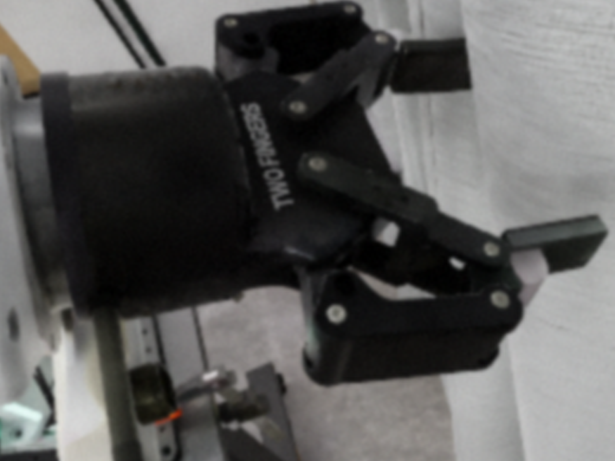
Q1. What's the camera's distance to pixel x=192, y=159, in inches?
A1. 7.5 in.

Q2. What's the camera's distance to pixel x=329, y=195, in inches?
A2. 8.5 in.

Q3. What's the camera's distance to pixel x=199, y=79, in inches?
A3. 8.1 in.

